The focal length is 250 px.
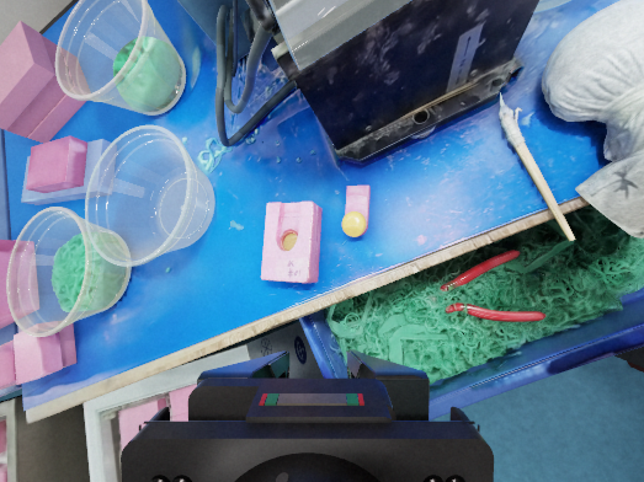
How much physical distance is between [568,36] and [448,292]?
23.6 cm

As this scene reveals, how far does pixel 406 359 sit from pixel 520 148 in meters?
0.24

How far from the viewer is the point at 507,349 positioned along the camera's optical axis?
26.8cm

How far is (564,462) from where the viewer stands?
0.70 m

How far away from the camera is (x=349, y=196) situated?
227 millimetres

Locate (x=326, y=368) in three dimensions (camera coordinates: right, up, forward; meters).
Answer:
(0.006, -0.144, 0.285)

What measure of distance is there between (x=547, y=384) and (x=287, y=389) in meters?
1.02

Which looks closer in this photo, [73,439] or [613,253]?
[613,253]

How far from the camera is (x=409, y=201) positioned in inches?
8.49

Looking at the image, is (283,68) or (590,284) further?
(590,284)

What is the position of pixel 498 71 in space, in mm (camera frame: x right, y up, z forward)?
(135, 130, 191)

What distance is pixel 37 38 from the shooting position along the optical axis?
14.03 inches

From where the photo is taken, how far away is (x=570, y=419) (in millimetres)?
711

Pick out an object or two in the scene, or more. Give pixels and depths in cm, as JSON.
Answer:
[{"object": "blue bin", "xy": [617, 333], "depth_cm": 20.9}, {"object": "grey cloth bag", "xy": [634, 64], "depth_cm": 13.6}, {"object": "clear plastic tub", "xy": [138, 202], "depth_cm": 30.0}, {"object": "pink block", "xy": [6, 82], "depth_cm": 34.1}]

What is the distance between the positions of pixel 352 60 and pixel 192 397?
0.18 m

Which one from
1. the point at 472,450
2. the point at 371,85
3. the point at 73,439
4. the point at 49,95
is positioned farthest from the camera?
the point at 73,439

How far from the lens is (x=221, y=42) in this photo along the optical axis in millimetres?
206

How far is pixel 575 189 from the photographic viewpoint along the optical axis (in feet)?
0.58
